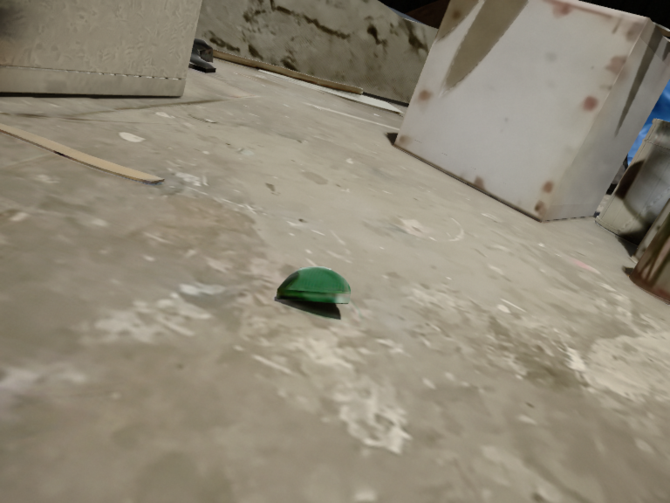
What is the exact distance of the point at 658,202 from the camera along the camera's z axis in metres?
0.903

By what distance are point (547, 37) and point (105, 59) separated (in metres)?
0.618

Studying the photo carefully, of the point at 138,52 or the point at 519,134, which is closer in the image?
the point at 138,52

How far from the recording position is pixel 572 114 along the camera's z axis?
2.559ft

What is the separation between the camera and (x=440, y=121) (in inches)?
36.44

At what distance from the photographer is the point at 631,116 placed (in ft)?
2.916

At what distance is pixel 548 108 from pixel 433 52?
23.2cm

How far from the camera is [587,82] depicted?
76.3 centimetres

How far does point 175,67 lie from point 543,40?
538 millimetres

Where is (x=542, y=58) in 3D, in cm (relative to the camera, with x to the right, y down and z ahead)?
(31.3, -29.0, 80.3)

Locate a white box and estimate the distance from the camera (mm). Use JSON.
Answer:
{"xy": [481, 117], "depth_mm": 876}

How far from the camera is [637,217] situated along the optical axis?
36.46 inches

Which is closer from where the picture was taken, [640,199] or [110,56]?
[110,56]

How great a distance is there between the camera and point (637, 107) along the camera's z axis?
0.889 metres

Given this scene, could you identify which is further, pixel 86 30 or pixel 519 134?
pixel 519 134

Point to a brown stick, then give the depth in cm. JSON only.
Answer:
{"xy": [327, 85], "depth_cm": 138.9}

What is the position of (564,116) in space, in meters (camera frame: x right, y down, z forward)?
(0.340, -0.200, 0.787)

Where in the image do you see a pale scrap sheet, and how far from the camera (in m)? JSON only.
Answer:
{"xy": [362, 98], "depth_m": 1.463}

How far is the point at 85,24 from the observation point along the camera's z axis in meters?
0.552

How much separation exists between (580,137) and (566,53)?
125 millimetres
